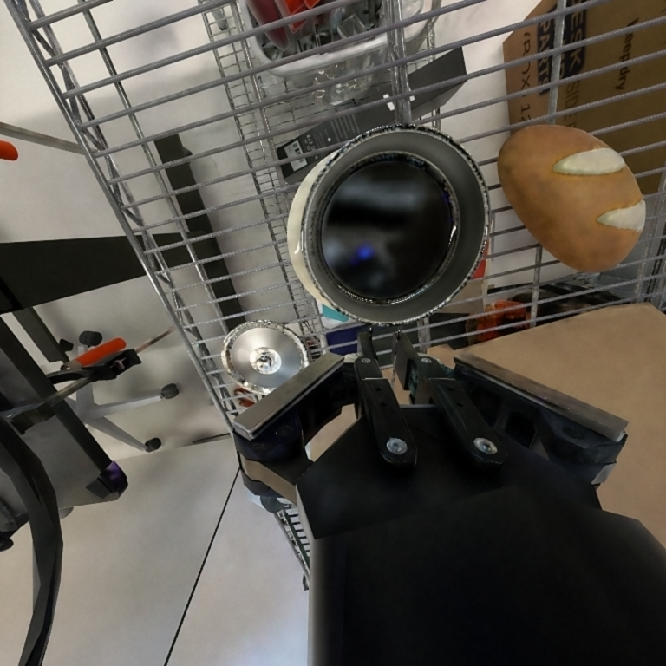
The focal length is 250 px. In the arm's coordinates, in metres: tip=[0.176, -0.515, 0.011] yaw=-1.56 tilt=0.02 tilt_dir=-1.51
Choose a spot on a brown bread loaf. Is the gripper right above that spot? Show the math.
Brown bread loaf: at (585, 218)
Going straight down, the gripper lands at: (363, 305)
Error right in the picture ≈ 0.148 m
Error up in the picture ≈ 0.080 m
Picture right, in the arm's axes = (cos(yaw), sin(yaw)) = (cos(-1.56), sin(-1.56)) = (0.011, -1.000)
Picture up, in the arm's axes = (-sin(yaw), cos(yaw)) = (1.000, 0.011)
Move = error right × picture right + error up × picture up = 0.148 × (0.011, -1.000) + 0.080 × (1.000, 0.011) = (0.082, -0.147) m
New position = tip + move = (0.176, -0.515) + (0.082, -0.147) = (0.258, -0.662) m
Distance to move = √(0.082² + (-0.147)²) = 0.168 m
Lined up (within 0.02 m)? 0.168 ≥ 0.02, so no
